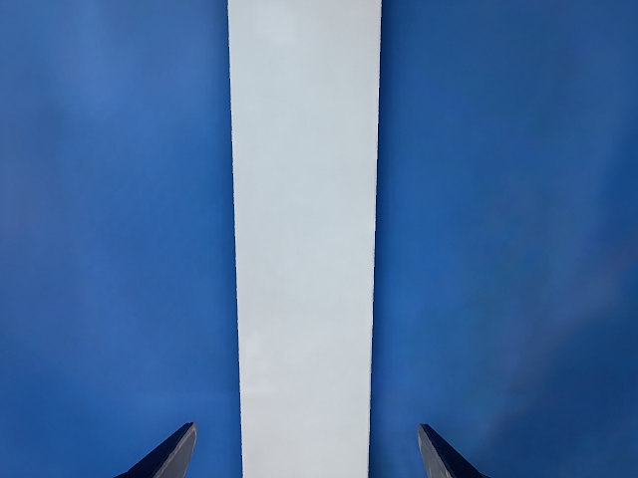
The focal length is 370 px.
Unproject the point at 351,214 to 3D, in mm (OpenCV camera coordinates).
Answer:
(11, -8, 122)

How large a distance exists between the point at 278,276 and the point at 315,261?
0.044 feet

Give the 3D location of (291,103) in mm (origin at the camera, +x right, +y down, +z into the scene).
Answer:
(-9, -42, 117)

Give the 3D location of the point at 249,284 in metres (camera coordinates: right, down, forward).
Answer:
(-0.023, 0.015, 0.126)

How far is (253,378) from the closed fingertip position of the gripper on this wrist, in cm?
2.4

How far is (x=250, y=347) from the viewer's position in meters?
0.130

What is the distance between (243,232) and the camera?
0.123 metres

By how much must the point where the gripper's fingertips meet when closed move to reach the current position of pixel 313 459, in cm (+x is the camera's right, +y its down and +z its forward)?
(0.2, 1.8, 0.8)

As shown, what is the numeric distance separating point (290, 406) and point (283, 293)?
0.042 m

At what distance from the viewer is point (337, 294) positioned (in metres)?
0.127

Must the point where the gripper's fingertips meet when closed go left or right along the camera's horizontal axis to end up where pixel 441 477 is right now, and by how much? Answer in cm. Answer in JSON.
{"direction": "right", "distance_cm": 3.6}

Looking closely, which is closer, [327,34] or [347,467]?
[327,34]

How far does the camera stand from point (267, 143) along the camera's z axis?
0.119 meters

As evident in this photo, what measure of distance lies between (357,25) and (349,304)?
0.289 feet

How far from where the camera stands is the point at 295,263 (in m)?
0.125

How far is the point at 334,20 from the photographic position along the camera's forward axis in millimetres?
113

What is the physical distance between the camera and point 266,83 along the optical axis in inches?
4.56

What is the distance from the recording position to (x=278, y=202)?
12.2 centimetres

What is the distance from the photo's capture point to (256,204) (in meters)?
0.122

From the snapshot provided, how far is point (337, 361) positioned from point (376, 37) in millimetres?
106

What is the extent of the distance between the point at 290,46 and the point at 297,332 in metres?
0.092

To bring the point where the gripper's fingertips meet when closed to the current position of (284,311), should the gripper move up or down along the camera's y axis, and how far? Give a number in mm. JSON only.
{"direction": "up", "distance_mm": 38}

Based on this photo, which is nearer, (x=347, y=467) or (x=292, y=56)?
(x=292, y=56)

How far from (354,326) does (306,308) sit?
0.69 inches
